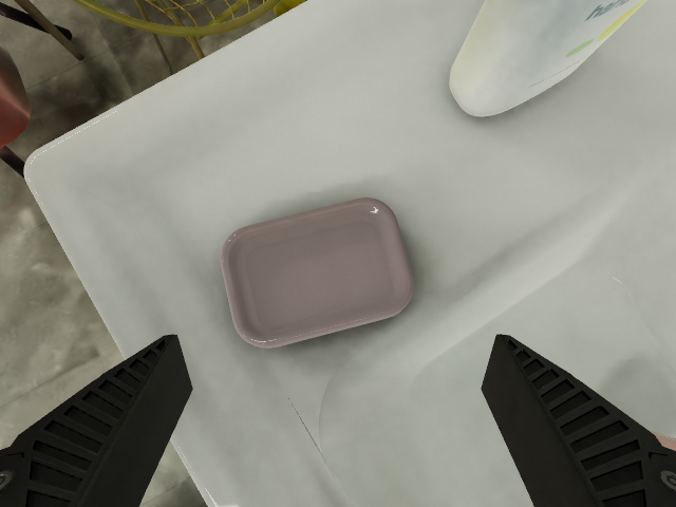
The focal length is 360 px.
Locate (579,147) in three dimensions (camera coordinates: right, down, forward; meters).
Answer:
(0.161, -0.071, 0.240)

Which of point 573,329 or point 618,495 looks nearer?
point 618,495

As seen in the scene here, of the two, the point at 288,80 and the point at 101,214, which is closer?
the point at 101,214

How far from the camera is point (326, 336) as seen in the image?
22.2 cm

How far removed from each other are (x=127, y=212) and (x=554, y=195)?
27.0 cm

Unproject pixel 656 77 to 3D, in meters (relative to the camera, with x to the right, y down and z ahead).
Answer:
(0.219, -0.121, 0.247)

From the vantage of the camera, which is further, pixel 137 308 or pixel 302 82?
pixel 302 82

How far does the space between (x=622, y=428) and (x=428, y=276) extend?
0.454 ft

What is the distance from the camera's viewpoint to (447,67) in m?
0.247

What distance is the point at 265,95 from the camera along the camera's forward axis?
231 mm

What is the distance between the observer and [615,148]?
0.240 m

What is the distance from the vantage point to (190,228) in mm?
229

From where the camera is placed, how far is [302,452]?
0.211 metres

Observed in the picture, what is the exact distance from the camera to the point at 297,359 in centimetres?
21.9

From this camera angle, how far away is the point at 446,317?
0.820ft

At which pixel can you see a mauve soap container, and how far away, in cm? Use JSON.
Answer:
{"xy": [273, 284], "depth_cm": 19.0}

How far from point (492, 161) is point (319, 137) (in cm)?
11.6

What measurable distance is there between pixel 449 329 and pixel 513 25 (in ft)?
0.646
